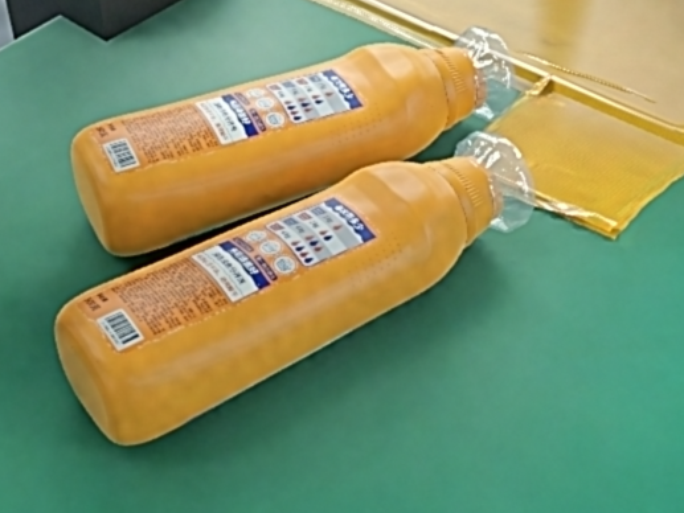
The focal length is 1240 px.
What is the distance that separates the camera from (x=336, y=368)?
71.2cm

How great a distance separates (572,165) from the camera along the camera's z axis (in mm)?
840

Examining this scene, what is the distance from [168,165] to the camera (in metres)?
0.742

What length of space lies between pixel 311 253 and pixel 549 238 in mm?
179

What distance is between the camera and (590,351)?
0.722 meters

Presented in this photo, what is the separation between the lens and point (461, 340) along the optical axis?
2.386 ft

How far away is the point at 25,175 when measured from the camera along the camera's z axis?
0.838 m

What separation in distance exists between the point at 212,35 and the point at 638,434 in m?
0.465

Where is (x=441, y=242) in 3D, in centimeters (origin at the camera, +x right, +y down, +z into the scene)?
(5.6, -0.8, 71.3)

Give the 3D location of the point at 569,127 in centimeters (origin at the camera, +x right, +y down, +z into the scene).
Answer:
(15.5, -8.8, 86.9)

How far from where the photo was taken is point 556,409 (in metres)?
0.691

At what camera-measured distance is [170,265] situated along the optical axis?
67.8 cm

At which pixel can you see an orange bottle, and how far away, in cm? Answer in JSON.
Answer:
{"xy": [151, 366], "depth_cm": 62.8}

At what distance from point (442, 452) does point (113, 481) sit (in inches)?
6.94
